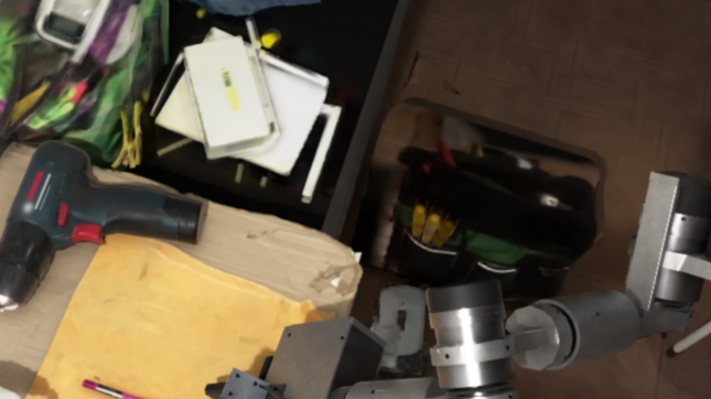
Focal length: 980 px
the white rectangular box at (222, 106) width across (m) = 0.08
farther target (the white rectangular panel at (293, 117), the black tool bag at (534, 207)) = black tool bag
the white rectangular box at (222, 106) vs the blue grey cordless drill closest = blue grey cordless drill
